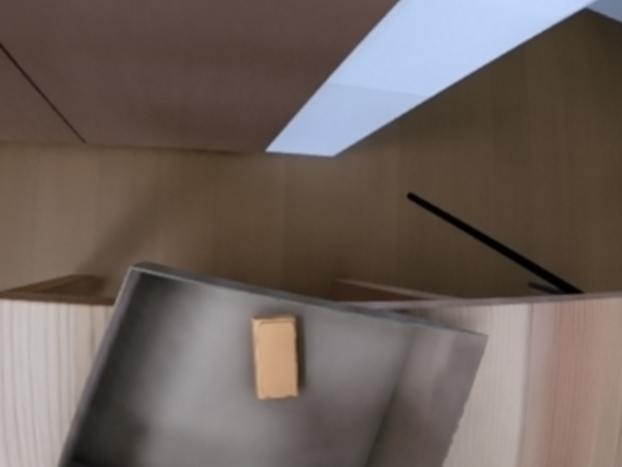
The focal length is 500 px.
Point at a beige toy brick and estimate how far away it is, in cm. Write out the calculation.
Location: (270, 358)
Edge pixels: (273, 315), (276, 397)
Apparent size = sqrt((276 - 273)^2 + (397 - 315)^2) = 82 px
True size ≈ 3.2 cm
Distance from the camera = focal length * true size / apparent size = 500 * 3.2 / 82 = 19.5 cm
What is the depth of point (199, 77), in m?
0.481
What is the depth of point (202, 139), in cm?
77.2
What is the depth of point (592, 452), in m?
0.250
